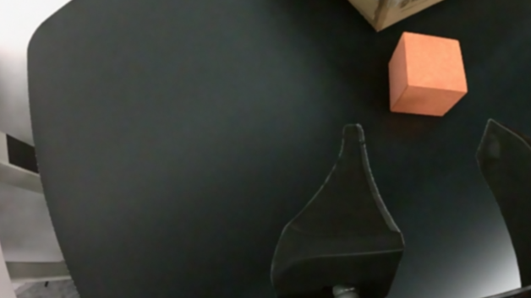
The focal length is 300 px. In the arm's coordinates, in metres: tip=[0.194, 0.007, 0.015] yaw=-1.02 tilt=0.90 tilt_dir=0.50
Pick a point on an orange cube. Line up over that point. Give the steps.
Orange cube: at (439, 82)
Spot straight below the gripper: (391, 166)
Offset right in the picture ≈ 0.021 m
Offset up in the picture ≈ 0.036 m
Picture right, in the arm's axes = (cos(yaw), sin(yaw)) = (cos(-1.02), sin(-1.02)) = (0.523, -0.852)
Picture up, in the arm's axes = (-sin(yaw), cos(yaw)) = (0.852, 0.523)
Move = offset right · picture right + offset up · picture up = 0.021 · (0.523, -0.852) + 0.036 · (0.852, 0.523) = (0.042, 0.001) m
Goal = tip + move = (0.194, 0.007) + (0.042, 0.001) = (0.236, 0.008) m
Length of the move = √(0.042² + 0.001²) = 0.042 m
Lined up already (within 0.02 m)? 0.042 ≥ 0.02, so no
